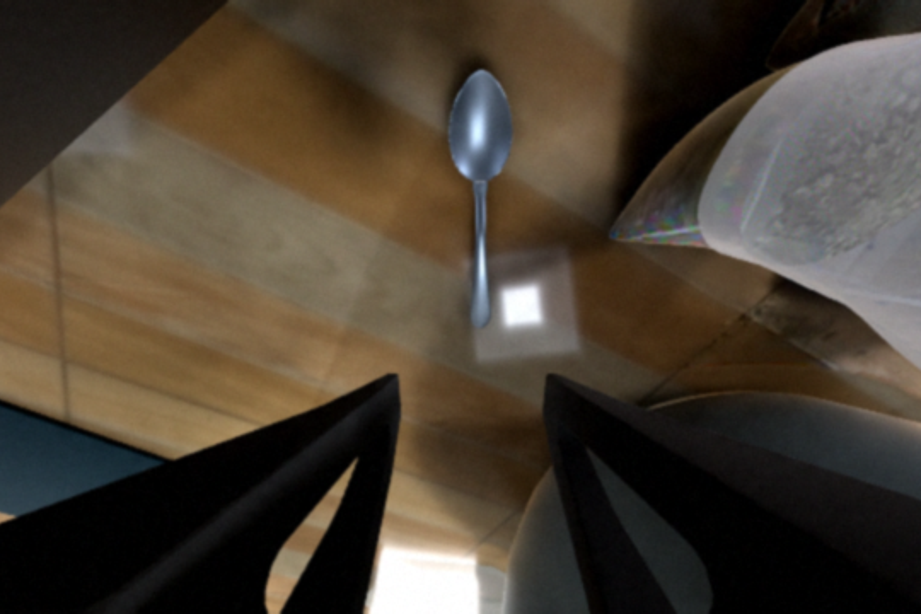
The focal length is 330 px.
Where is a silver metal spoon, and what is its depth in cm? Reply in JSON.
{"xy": [478, 152], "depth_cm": 16.4}
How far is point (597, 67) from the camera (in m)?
0.15
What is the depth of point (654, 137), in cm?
16.3
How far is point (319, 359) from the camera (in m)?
0.23
